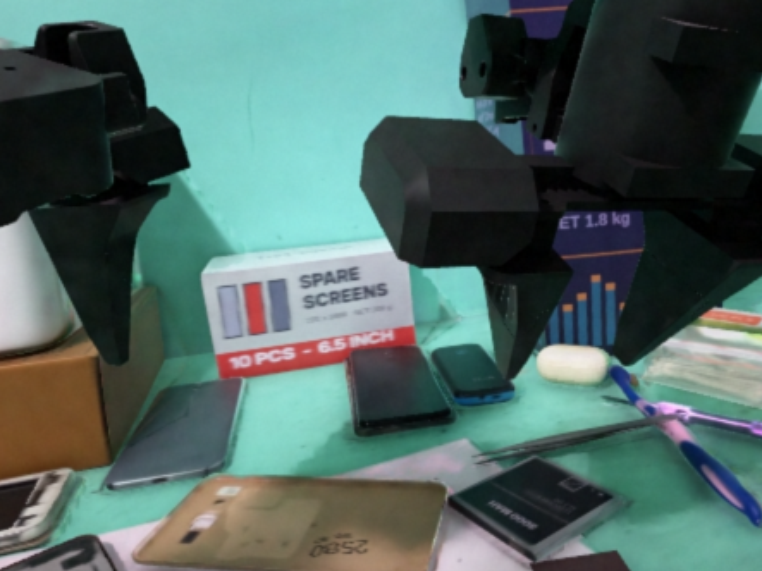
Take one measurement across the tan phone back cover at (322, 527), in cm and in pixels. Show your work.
Physical size ≈ 15.7 cm
Edges: (160, 522), (438, 532)
Apparent size = √((438 − 160)² + (532 − 522)²) = 278 px
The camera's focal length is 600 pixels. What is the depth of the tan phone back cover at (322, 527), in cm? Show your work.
Distance from the camera = focal length × physical size ÷ apparent size = 600 × 15.7 ÷ 278 = 33.9 cm
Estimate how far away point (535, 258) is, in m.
0.20
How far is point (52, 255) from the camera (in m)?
0.25
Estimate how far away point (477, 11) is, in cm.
60.4
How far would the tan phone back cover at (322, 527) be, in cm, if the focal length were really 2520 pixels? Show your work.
Distance from the camera = focal length × physical size ÷ apparent size = 2520 × 15.7 ÷ 278 = 142.3 cm
